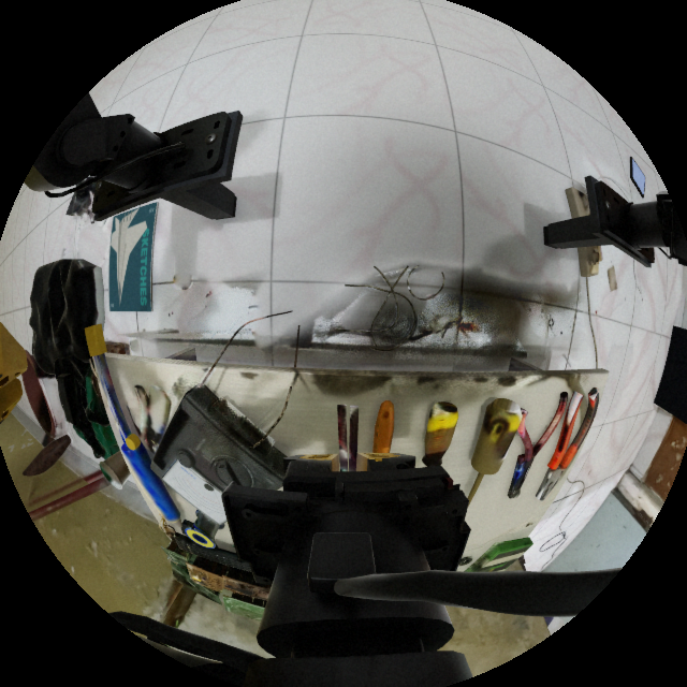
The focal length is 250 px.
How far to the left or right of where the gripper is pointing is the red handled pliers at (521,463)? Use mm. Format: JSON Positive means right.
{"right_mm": 222}
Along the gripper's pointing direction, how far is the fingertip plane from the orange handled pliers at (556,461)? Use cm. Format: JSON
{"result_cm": 5.8}
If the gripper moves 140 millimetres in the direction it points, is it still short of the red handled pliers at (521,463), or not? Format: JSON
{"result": false}
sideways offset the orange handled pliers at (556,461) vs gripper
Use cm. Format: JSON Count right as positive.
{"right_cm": 30.0}
